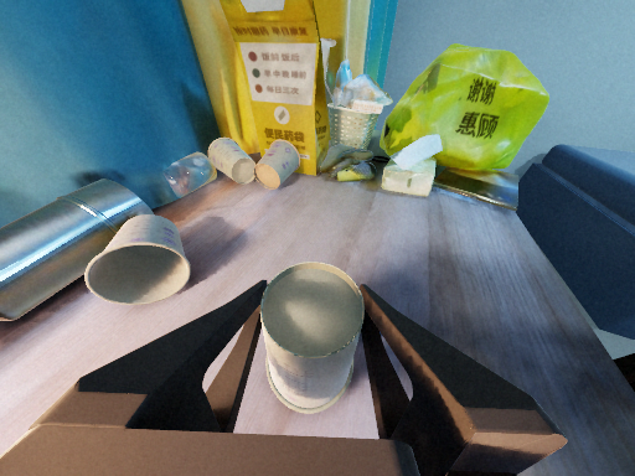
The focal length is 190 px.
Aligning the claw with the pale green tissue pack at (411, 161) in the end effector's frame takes 17.2 centimeters right and 5.1 centimeters up.
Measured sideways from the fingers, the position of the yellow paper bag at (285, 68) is 5.6 centimeters left.
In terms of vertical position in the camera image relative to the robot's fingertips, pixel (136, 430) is further down.
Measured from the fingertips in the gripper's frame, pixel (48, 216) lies 26.7 centimeters left, 1.6 centimeters up and 8.4 centimeters forward.
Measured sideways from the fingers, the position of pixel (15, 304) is 25.8 centimeters left.
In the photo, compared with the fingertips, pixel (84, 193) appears higher.
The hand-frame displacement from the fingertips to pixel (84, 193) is 26.3 centimeters left, 3.0 centimeters up and 11.9 centimeters forward.
